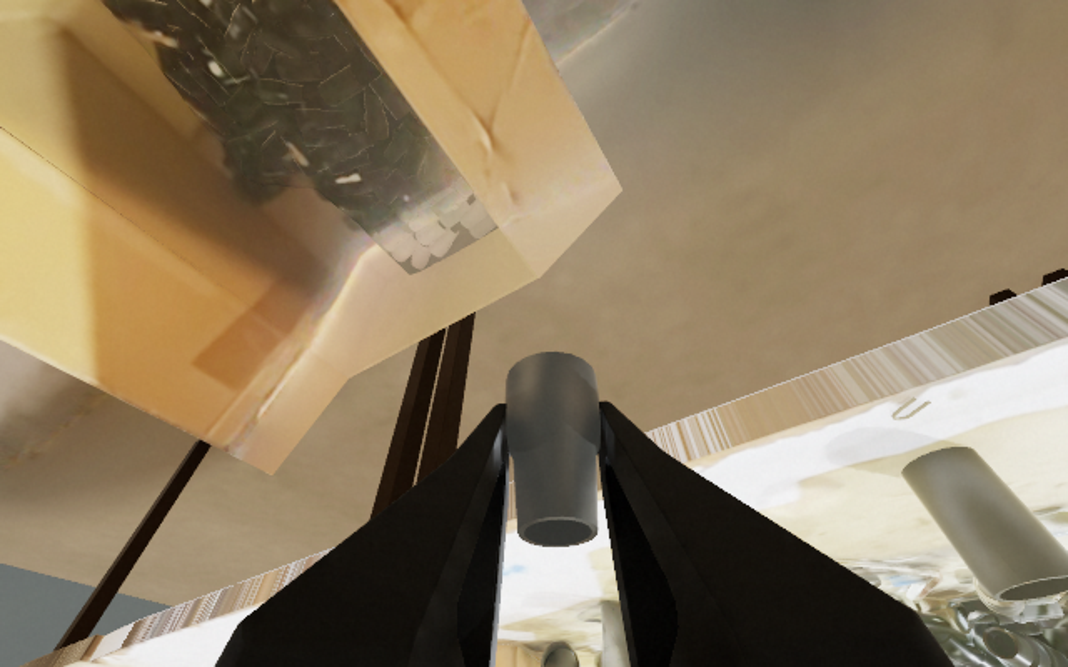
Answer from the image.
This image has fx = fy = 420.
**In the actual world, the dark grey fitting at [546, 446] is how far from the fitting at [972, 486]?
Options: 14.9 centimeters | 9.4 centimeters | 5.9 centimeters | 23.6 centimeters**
14.9 centimeters

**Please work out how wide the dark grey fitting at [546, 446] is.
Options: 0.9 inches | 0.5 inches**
0.9 inches

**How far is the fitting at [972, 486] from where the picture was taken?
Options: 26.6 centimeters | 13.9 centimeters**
13.9 centimeters

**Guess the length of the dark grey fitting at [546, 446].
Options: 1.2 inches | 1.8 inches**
1.8 inches

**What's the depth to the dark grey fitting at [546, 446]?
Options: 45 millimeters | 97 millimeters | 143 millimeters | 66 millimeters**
97 millimeters

